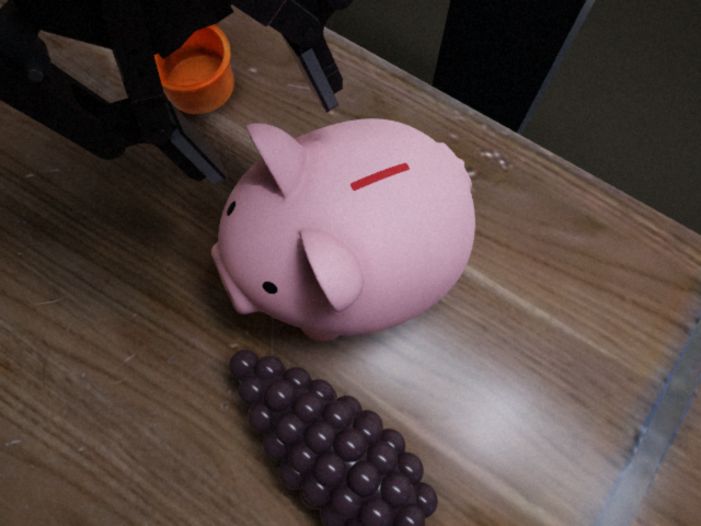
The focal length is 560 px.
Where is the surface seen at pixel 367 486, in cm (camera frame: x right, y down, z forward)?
(0.8, 11.0, 27.8)

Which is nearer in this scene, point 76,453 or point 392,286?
point 392,286

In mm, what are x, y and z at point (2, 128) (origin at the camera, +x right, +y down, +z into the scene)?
(-255, -99, 412)

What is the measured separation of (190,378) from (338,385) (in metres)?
0.095

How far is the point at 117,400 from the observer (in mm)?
352

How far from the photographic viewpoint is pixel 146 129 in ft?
0.726

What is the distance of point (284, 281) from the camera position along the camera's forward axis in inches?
10.71

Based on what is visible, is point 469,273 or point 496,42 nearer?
point 469,273

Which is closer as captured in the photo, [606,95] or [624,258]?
[624,258]

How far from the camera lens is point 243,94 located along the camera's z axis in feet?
1.380

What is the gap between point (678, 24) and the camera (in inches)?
59.03

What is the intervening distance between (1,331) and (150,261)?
0.104m

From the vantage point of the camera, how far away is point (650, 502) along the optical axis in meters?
0.332

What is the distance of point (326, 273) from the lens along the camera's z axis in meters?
0.241

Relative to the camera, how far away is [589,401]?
13.80 inches

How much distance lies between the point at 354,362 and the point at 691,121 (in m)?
1.416

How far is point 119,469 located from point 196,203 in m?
0.178
